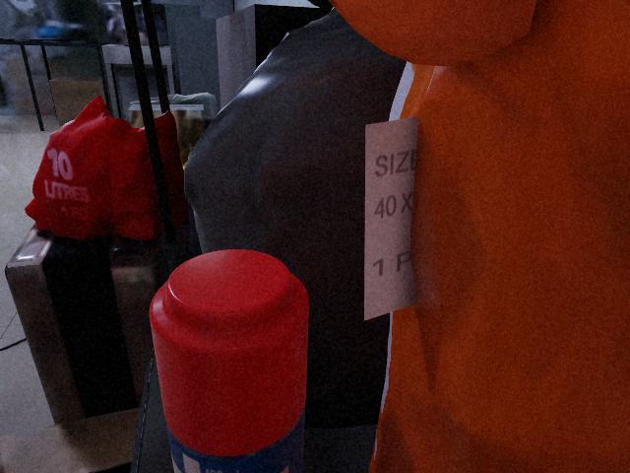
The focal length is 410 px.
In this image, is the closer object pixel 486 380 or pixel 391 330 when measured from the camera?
pixel 486 380

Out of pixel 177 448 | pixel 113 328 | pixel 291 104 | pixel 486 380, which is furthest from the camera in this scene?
pixel 113 328

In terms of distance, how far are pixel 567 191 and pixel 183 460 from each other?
0.543 ft

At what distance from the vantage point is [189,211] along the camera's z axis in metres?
1.40

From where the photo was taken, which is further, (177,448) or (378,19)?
(177,448)

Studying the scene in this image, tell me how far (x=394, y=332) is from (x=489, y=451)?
61 millimetres

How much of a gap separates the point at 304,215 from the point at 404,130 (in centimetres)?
13.9

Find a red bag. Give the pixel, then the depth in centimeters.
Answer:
[111, 160], 68.1 centimeters

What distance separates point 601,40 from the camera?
0.07 metres

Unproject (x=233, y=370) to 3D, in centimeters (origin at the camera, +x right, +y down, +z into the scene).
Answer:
(-2.7, 4.4, 13.8)

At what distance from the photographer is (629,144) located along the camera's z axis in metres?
0.06

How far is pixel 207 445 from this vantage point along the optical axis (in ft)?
0.50

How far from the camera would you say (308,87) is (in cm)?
20.7

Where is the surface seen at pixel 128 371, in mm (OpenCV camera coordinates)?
(-368, 265, 817)

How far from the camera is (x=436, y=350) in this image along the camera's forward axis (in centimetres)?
10.0

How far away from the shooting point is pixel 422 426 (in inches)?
5.00

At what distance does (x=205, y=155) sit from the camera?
23.0 centimetres

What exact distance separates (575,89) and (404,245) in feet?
0.17
